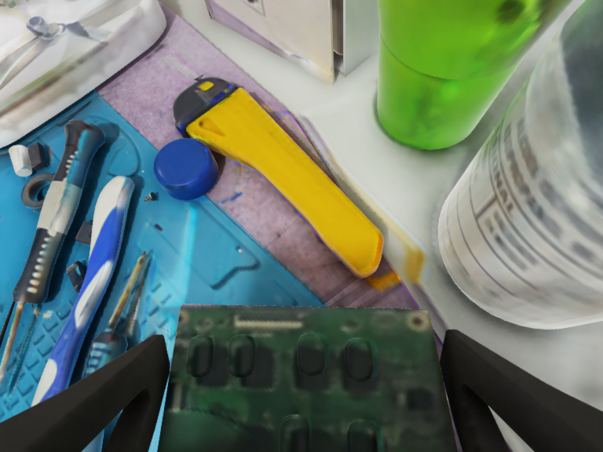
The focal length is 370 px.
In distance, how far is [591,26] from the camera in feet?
0.238

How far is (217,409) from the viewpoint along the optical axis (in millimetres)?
104

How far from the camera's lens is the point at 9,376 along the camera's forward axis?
17.1 centimetres

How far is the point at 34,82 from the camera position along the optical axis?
203 mm

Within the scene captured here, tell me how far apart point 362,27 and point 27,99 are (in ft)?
0.620

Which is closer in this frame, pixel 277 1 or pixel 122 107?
pixel 277 1

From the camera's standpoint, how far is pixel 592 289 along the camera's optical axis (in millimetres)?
99

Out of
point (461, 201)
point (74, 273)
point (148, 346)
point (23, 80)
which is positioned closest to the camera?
point (148, 346)

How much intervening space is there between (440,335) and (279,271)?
78 millimetres

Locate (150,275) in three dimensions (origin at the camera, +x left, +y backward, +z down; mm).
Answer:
(75, -181, 25)

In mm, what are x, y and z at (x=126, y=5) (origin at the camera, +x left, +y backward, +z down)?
(104, -218, -132)

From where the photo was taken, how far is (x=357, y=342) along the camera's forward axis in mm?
105

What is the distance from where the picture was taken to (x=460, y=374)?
9.6 cm

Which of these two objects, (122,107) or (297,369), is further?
(122,107)

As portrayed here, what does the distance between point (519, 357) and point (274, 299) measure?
0.109m

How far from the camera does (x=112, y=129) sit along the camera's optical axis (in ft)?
0.707

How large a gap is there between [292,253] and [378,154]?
0.073m
